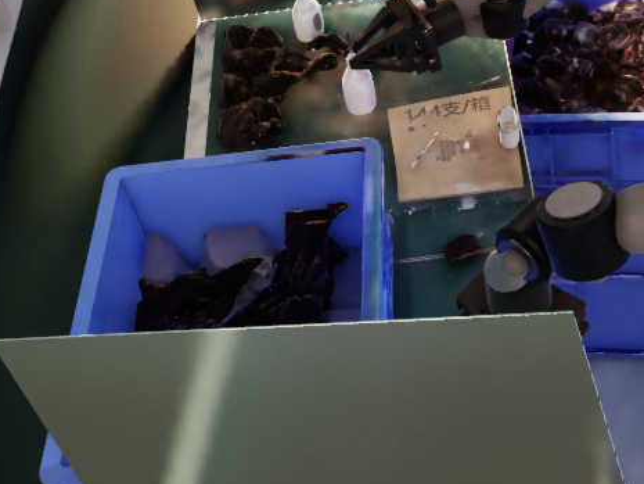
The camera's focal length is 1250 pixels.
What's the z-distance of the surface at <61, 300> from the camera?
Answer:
1.51m
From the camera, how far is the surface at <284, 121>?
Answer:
1.65m
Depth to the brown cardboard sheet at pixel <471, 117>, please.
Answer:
1.59m
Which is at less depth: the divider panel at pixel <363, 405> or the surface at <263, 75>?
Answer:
the divider panel at pixel <363, 405>
